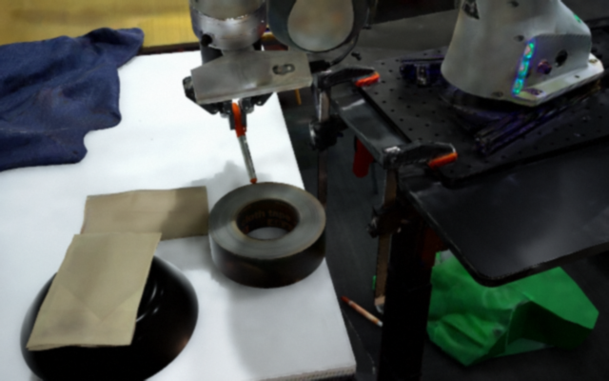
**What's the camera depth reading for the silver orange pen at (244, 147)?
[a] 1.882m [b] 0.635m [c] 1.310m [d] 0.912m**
[d] 0.912m

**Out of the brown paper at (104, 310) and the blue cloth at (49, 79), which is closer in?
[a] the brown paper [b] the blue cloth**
[a] the brown paper

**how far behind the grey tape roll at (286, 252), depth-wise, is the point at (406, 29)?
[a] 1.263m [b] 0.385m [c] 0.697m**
[b] 0.385m

